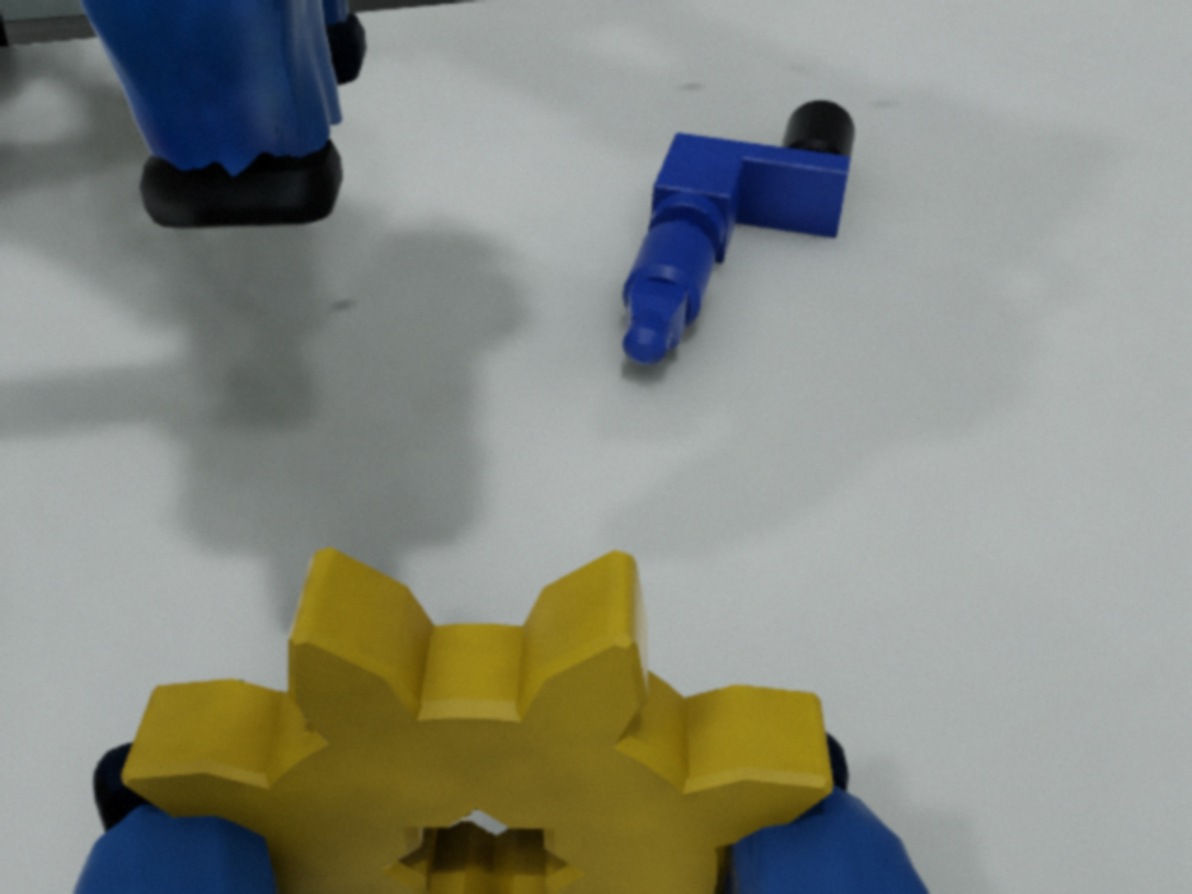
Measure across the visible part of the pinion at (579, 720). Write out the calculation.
Physical size ≈ 5.7 cm
Opposite edges: (141, 720), (822, 720)
Size in pixels = 822 − 141 = 681 px
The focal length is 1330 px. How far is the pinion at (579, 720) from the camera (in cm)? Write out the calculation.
Depth = focal length × physical size ÷ size in pixels = 1330 × 5.7 ÷ 681 = 11.1 cm
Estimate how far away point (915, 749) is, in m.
0.18
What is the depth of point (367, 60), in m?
0.35
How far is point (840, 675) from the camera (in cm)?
19.0
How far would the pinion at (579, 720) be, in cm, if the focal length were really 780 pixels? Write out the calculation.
Depth = focal length × physical size ÷ size in pixels = 780 × 5.7 ÷ 681 = 6.5 cm
